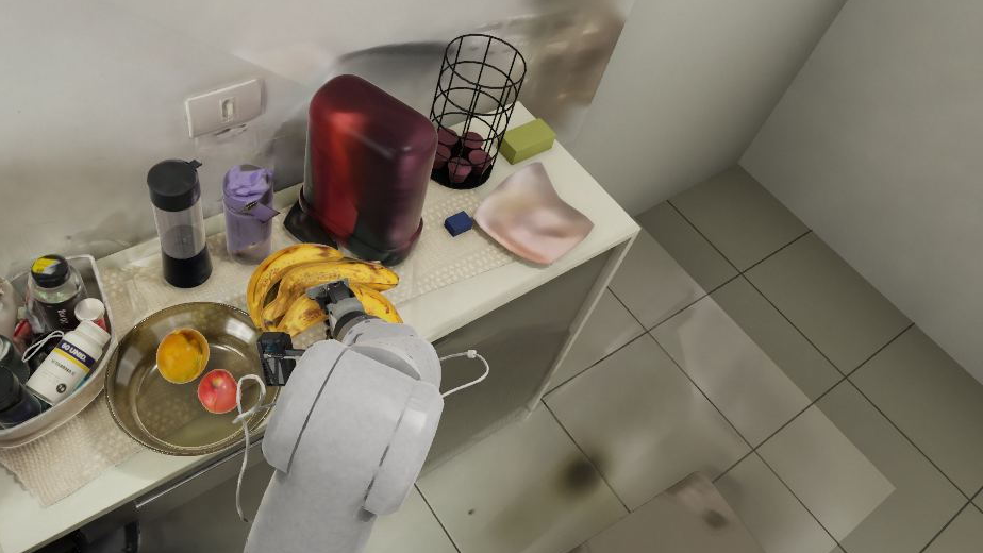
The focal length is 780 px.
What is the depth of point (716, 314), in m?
2.631
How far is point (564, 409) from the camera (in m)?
2.317
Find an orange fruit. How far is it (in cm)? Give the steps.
Position in the image: (173, 355)
Edge pixels: (182, 328), (182, 382)
Size in the image = 382 − 328 = 54 px
Real size ≈ 8.0 cm
Distance = focal length × real size ÷ size in the image = 780 × 8.0 ÷ 54 = 115.6 cm
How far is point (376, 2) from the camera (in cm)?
127.4
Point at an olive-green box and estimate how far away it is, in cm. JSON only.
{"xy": [516, 148], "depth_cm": 157.8}
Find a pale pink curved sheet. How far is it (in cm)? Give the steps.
Position in the image: (540, 220)
Edge pixels: (501, 182), (562, 255)
Size in the image = √((562 − 501)² + (255 − 182)²) = 95 px
Real size ≈ 19.0 cm
Distance = focal length × real size ÷ size in the image = 780 × 19.0 ÷ 95 = 156.0 cm
